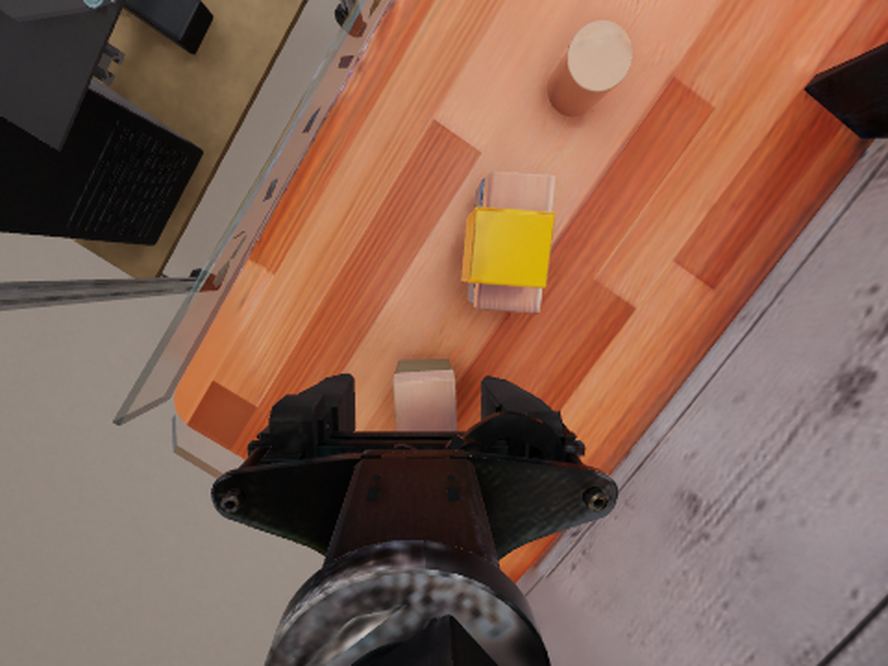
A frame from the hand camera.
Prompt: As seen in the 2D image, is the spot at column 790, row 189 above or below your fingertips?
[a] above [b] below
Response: [a]

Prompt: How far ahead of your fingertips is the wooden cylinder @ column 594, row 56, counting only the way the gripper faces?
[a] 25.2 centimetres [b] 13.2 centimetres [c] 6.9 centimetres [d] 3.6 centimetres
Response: [d]

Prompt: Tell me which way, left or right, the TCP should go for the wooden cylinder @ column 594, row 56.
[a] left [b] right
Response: [b]

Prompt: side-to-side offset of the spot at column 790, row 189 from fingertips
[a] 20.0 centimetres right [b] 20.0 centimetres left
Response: [a]

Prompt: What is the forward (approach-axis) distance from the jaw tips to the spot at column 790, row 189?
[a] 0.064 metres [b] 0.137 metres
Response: [a]

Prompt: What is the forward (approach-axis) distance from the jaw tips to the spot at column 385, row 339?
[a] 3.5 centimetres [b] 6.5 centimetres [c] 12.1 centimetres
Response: [b]

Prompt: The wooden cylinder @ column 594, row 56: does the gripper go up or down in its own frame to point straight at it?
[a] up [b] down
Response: [a]

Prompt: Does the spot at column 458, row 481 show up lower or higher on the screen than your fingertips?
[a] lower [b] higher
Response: [a]

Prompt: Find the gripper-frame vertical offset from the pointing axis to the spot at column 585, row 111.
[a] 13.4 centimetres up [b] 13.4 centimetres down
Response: [a]

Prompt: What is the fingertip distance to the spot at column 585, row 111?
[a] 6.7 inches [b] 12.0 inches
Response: [a]

